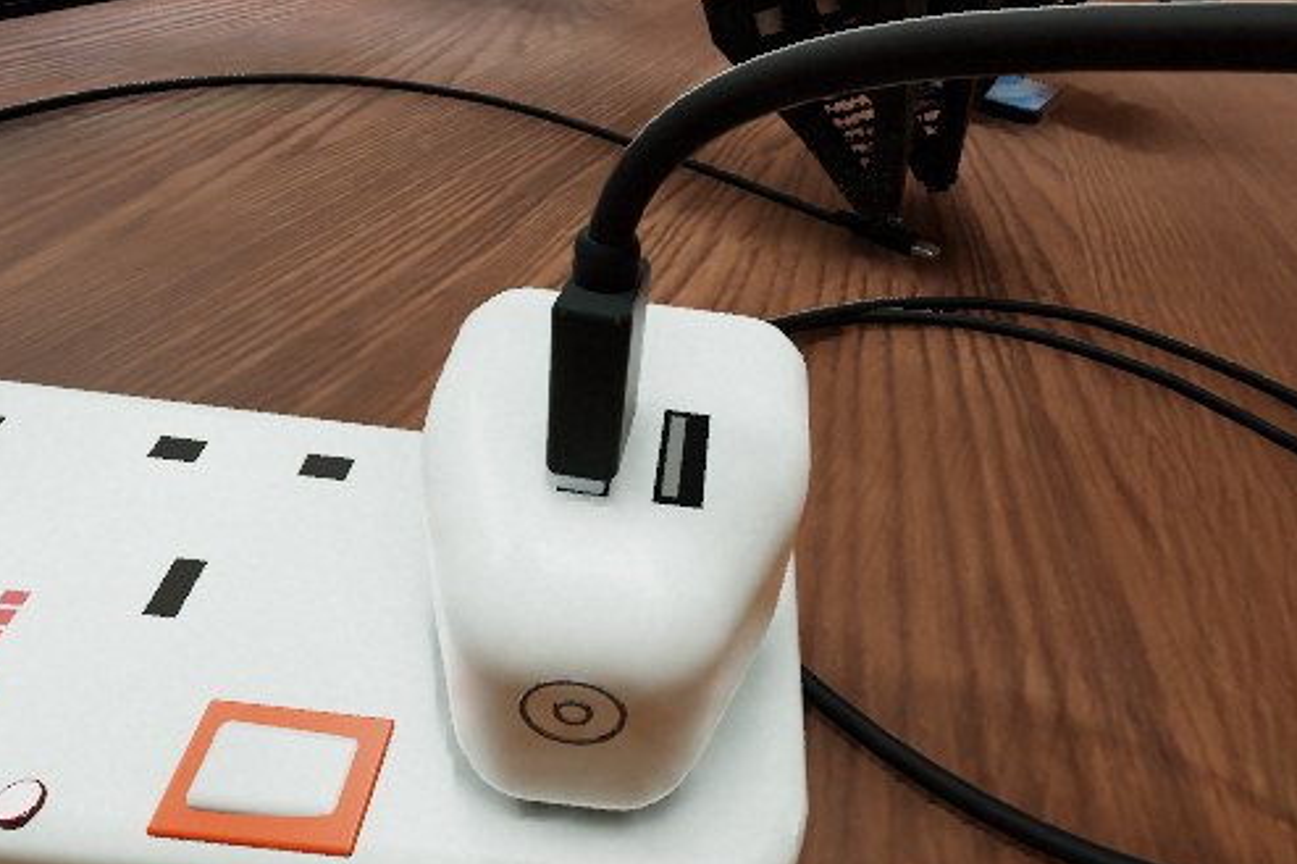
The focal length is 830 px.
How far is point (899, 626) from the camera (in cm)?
15.3
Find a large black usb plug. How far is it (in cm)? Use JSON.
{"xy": [605, 311], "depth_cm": 7.1}
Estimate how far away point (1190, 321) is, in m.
0.272
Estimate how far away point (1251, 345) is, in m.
0.263
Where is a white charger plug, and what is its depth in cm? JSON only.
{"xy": [578, 642], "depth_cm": 7.4}
